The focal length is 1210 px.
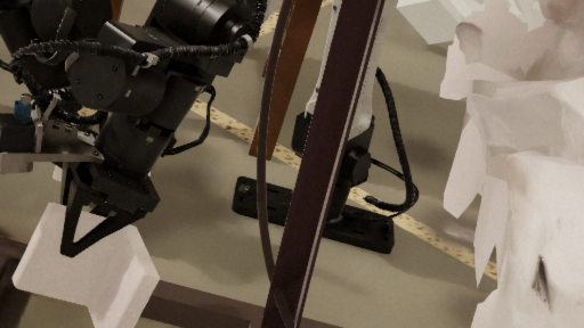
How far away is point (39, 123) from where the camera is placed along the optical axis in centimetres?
103.3

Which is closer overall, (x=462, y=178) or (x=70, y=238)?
(x=70, y=238)

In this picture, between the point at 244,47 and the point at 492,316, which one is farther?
the point at 492,316

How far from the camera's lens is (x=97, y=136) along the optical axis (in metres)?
1.08

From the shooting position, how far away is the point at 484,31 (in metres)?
1.49

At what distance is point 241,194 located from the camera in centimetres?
144.2

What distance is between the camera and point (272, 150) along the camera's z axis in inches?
60.81

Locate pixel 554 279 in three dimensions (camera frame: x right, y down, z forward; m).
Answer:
(0.251, 0.110, 1.152)

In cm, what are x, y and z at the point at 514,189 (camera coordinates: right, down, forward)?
(22.1, 2.5, 120.1)

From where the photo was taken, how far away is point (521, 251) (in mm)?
1164

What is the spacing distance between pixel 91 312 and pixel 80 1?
302mm

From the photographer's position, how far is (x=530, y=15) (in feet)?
6.99

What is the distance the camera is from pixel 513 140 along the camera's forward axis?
1.31 metres

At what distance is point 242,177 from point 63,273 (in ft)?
1.31

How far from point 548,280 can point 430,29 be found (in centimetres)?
88.6

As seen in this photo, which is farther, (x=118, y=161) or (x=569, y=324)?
(x=569, y=324)

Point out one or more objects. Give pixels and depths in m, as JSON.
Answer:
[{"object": "black cord", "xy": [261, 199], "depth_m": 1.023}, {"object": "brown stand", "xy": [337, 79], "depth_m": 0.937}]
